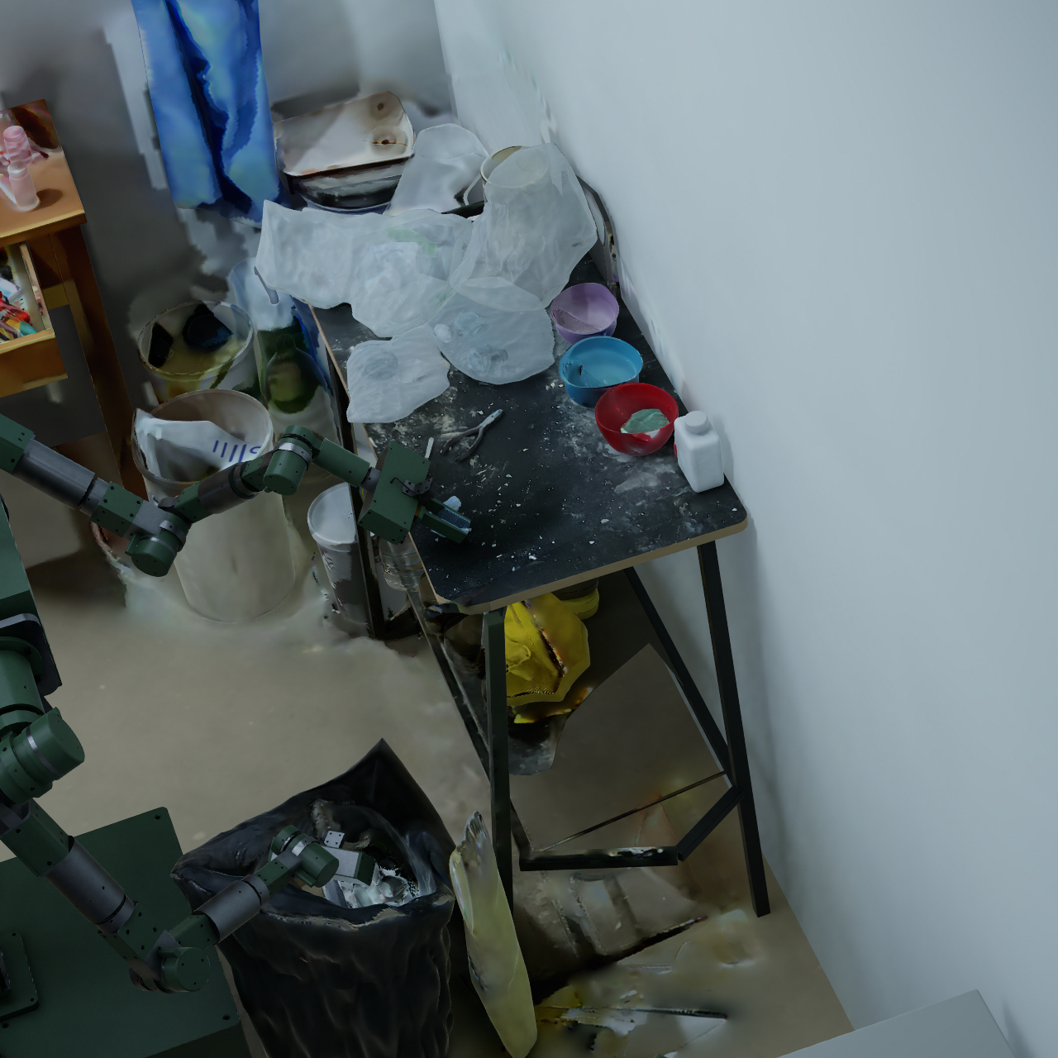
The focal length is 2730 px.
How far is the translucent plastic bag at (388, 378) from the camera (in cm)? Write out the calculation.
Real span ≈ 17.2 cm
Edge pixels: (348, 390), (447, 361)
Span in the image = √((447 - 348)² + (390 - 361)²) = 103 px
Depth = focal length · real span / span in the image = 2730 · 17.2 / 103 = 455.9 cm
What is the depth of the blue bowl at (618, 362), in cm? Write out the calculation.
Real span ≈ 12.9 cm
Edge pixels: (566, 387), (633, 346)
Span in the image = √((633 - 566)² + (387 - 346)²) = 79 px
Depth = focal length · real span / span in the image = 2730 · 12.9 / 79 = 445.8 cm
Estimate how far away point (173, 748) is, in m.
5.25
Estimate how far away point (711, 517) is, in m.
4.20
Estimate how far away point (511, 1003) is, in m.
4.53
